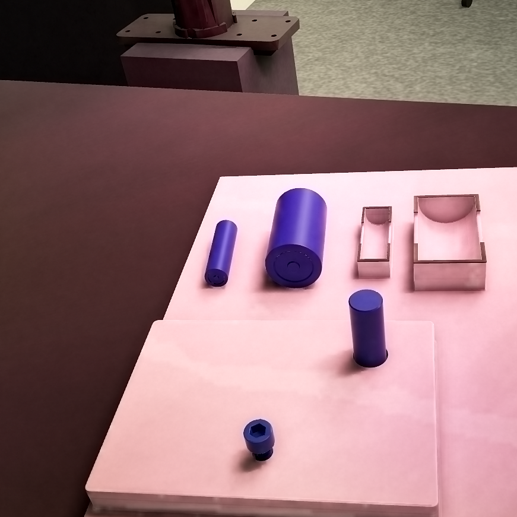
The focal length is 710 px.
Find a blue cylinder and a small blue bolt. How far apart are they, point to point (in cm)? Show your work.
Blue cylinder: at (365, 313), depth ≈ 32.1 cm
Small blue bolt: at (255, 434), depth ≈ 30.5 cm
Difference across the image ≈ 7.0 cm
Depth difference = 32.1 - 30.5 = 1.6 cm
Straight-line distance = sqrt(difference across the image^2 + depth difference^2) = sqrt(7.0^2 + 1.6^2) = 7.2 cm
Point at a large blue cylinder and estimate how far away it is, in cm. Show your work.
Location: (286, 241)
Edges: (270, 233), (324, 242)
Size in pixels = sqrt((324 - 270)^2 + (242 - 233)^2) = 55 px
Actual size ≈ 3.2 cm
Depth = focal length * actual size / size in pixels = 710 * 3.2 / 55 = 41.3 cm
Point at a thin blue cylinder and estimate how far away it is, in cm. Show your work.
Location: (225, 241)
Edges: (210, 251), (232, 255)
Size in pixels = sqrt((232 - 210)^2 + (255 - 251)^2) = 22 px
Actual size ≈ 1.4 cm
Depth = focal length * actual size / size in pixels = 710 * 1.4 / 22 = 45.2 cm
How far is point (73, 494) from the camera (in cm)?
32.7
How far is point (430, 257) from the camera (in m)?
0.42
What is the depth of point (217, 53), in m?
0.74
